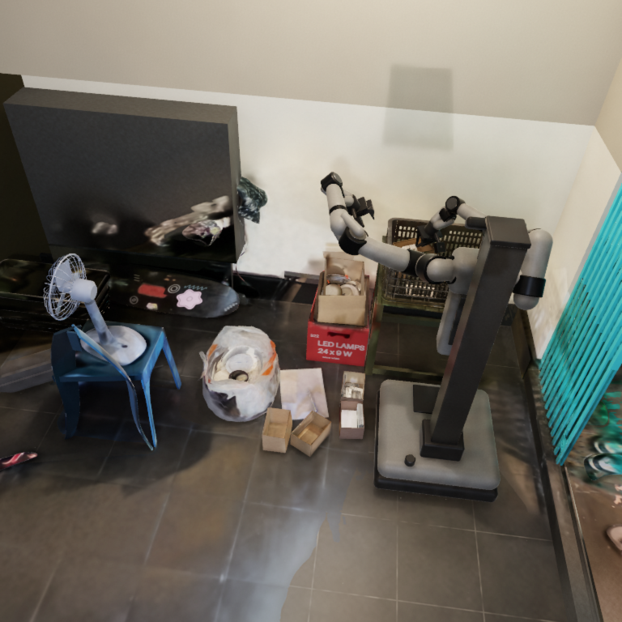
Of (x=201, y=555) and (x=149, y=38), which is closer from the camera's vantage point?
(x=201, y=555)

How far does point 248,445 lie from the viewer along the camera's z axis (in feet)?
8.178

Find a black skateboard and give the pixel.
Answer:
(225, 300)

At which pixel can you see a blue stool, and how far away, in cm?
(67, 360), 221.6 cm

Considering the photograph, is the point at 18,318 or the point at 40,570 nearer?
the point at 40,570

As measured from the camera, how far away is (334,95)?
241.5 cm

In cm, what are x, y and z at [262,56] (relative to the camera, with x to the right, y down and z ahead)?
(-19.8, -102.9, 234.1)

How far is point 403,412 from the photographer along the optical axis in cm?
242.3

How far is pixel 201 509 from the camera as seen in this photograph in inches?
89.32

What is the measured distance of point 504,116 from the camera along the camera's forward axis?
7.840 feet

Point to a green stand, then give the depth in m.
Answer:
(377, 316), 2.559 m

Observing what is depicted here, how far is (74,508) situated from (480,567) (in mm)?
1562

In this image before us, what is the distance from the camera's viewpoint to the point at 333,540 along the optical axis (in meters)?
2.197

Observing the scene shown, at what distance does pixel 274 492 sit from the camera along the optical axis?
7.666 ft

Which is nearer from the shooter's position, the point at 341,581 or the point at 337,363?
the point at 341,581

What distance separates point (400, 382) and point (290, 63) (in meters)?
1.416

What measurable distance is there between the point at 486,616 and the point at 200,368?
1596 mm

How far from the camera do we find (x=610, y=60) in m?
2.202

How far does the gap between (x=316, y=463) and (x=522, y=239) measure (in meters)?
1.322

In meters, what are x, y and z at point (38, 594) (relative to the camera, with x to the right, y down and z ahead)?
(-0.945, 0.984, 2.008)
